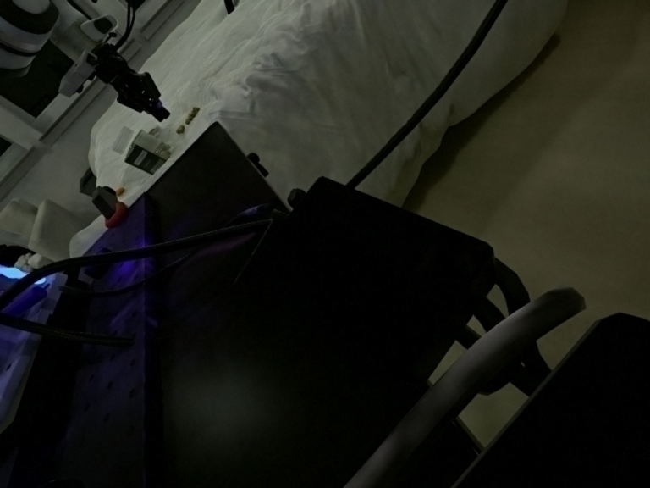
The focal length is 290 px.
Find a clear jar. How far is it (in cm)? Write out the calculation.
Pixel: (136, 151)
Edges: (133, 166), (150, 134)
Size in pixels = √((150 − 133)² + (166 − 134)²) = 36 px
Real size ≈ 8.7 cm
Depth = focal length × real size ÷ size in pixels = 290 × 8.7 ÷ 36 = 70.1 cm
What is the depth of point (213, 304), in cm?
21.5
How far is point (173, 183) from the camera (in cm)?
40.4
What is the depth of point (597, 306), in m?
0.68
